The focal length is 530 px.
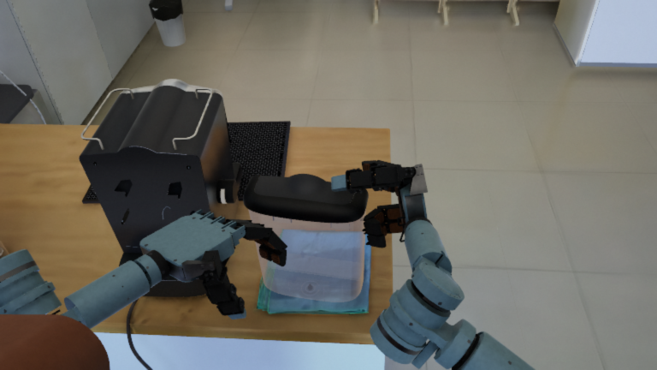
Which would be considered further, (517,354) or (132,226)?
(517,354)

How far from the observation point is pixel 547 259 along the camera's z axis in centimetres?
206.3

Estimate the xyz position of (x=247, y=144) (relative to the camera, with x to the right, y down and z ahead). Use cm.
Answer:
(-20.0, -10.1, 130.7)

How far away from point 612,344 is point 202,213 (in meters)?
1.584

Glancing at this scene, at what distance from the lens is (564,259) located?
206.0 cm

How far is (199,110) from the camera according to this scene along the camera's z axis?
0.921 m

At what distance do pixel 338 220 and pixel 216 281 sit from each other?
210 millimetres

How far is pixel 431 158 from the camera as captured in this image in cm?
256.0

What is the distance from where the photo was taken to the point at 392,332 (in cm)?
60.1

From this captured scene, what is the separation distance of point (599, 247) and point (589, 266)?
123mm

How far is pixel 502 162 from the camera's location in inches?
99.14

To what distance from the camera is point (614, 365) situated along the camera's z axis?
5.640 feet

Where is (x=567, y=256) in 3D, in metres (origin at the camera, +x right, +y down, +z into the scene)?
(0.938, 0.280, 2.069)

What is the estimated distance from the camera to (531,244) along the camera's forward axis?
2.122 meters

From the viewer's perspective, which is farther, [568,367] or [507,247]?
[507,247]

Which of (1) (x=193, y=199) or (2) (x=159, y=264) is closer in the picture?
(2) (x=159, y=264)

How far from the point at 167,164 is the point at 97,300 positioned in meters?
0.274
